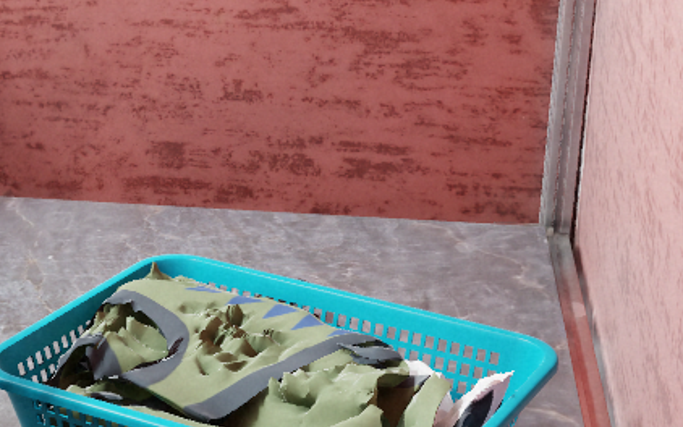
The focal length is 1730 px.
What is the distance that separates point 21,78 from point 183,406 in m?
0.732

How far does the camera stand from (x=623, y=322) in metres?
1.397

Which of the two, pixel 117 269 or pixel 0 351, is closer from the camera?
pixel 0 351

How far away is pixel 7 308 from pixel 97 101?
35.3 cm

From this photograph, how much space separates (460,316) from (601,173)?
19.0 centimetres

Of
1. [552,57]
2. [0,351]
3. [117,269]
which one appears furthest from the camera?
[552,57]

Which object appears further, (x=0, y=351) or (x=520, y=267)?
(x=520, y=267)

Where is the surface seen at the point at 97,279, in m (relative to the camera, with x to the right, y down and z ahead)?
(-0.226, 0.061, 1.616)

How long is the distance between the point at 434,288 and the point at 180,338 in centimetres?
41.4

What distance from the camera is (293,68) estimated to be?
181.2 centimetres

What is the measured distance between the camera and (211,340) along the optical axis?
1.295m

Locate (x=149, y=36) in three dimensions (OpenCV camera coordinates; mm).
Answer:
(-199, -184, 1805)

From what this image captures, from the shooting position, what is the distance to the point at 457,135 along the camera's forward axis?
1833mm

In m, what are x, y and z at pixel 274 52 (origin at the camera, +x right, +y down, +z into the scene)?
(-0.070, -0.167, 1.806)

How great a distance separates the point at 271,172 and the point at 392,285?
10.95 inches

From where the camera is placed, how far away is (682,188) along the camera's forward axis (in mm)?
1119

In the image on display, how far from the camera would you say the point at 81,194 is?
6.148ft

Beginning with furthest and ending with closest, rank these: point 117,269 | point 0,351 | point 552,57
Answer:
1. point 552,57
2. point 117,269
3. point 0,351

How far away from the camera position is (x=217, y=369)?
124.6cm

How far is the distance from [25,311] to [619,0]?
1.942ft

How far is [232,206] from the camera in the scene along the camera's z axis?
73.71 inches

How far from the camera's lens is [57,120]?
184.3 centimetres

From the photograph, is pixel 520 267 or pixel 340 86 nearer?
pixel 520 267
